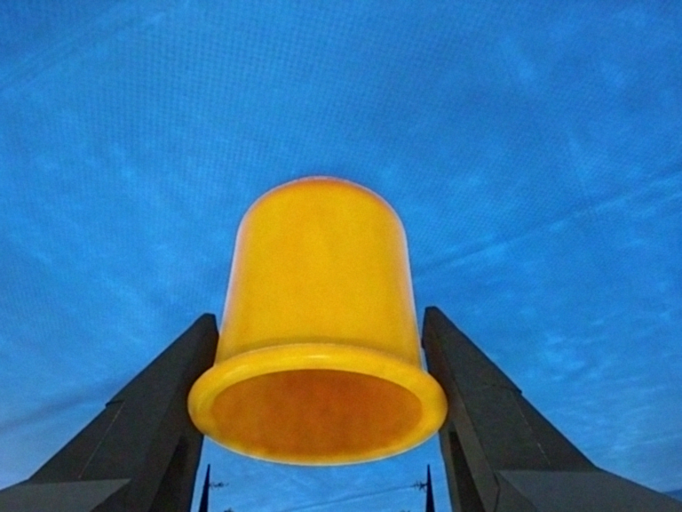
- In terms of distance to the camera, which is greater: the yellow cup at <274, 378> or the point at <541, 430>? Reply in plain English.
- It's the yellow cup at <274, 378>.
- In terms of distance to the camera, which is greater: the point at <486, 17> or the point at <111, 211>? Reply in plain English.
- It's the point at <111, 211>.
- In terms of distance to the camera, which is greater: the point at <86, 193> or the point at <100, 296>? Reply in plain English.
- It's the point at <100, 296>.
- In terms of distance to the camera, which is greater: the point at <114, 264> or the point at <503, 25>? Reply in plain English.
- It's the point at <114, 264>.
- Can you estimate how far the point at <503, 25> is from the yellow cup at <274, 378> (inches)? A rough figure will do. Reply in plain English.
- approx 5 in
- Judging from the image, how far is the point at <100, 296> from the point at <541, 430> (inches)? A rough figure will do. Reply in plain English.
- I'd say 9 in.
